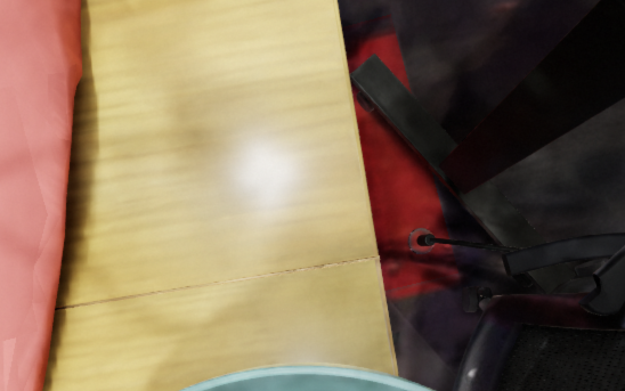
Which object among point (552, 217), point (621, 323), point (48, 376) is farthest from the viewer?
point (552, 217)

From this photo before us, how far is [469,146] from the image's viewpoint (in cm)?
68.2

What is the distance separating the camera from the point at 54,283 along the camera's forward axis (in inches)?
6.25

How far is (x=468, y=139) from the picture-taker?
0.671 meters

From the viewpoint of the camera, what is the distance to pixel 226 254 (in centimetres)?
17.0

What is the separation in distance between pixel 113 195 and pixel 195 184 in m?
0.037

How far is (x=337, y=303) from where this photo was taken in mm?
164

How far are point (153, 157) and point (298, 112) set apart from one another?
66mm

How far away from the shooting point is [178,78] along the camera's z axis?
0.187 m

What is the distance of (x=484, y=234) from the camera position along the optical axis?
2.937ft

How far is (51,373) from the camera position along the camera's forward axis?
0.163m

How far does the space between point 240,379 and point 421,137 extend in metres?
0.806

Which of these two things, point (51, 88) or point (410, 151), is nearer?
point (51, 88)

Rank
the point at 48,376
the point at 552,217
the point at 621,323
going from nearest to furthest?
the point at 48,376
the point at 621,323
the point at 552,217

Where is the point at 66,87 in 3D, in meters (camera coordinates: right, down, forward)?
(-0.098, -0.041, 0.168)

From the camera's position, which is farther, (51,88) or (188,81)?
(188,81)

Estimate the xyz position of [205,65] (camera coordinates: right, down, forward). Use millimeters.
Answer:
(-47, -54, 188)

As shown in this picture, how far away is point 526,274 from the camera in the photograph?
796mm

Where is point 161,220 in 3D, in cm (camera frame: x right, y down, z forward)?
(-6.6, 1.2, 17.4)

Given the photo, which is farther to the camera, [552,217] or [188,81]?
[552,217]

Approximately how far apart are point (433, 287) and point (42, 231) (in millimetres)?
835

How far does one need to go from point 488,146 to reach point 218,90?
54.4cm

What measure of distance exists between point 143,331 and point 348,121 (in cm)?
12.6
